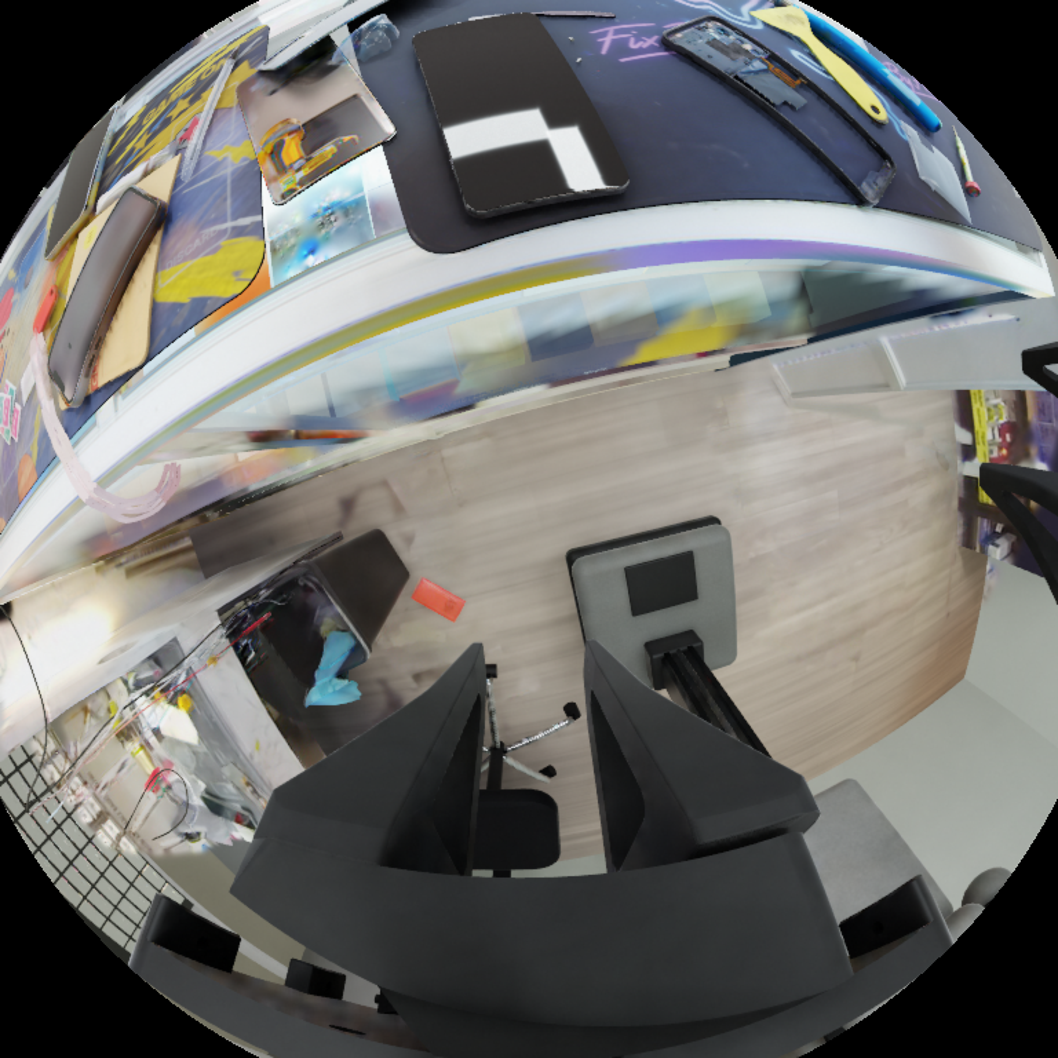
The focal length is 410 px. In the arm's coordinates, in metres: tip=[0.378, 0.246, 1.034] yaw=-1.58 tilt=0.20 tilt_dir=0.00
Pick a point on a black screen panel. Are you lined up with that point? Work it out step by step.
Black screen panel: at (531, 110)
Going straight down, the gripper lands at: (529, 458)
Offset right in the image ≈ 0.005 m
Offset up in the image ≈ 0.224 m
Image right, in the arm's axes = (cos(yaw), sin(yaw)) = (cos(-1.58), sin(-1.58)) = (-0.009, -1.000)
Image up, in the arm's axes = (-sin(yaw), cos(yaw)) = (1.000, -0.009)
Move = offset right · image right + offset up · image up = 0.005 · (-0.009, -1.000) + 0.224 · (1.000, -0.009) = (0.224, -0.007) m
Goal = tip + move = (0.378, 0.246) + (0.224, -0.007) = (0.602, 0.239) m
Length of the move = √(0.224² + (-0.007)²) = 0.224 m
Lined up (within 0.02 m)? 0.224 ≥ 0.02, so no
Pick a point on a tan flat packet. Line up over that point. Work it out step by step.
Tan flat packet: at (134, 321)
Going straight down, the gripper lands at: (529, 458)
Offset right in the image ≈ -0.234 m
Offset up in the image ≈ 0.158 m
Image right, in the arm's axes = (cos(yaw), sin(yaw)) = (cos(-1.58), sin(-1.58)) = (-0.009, -1.000)
Image up, in the arm's axes = (-sin(yaw), cos(yaw)) = (1.000, -0.009)
Move = offset right · image right + offset up · image up = -0.234 · (-0.009, -1.000) + 0.158 · (1.000, -0.009) = (0.160, 0.233) m
Goal = tip + move = (0.378, 0.246) + (0.160, 0.233) = (0.538, 0.479) m
Length of the move = √(0.160² + 0.233²) = 0.283 m
Lined up before moving (within 0.02 m)? 0.283 ≥ 0.02, so no
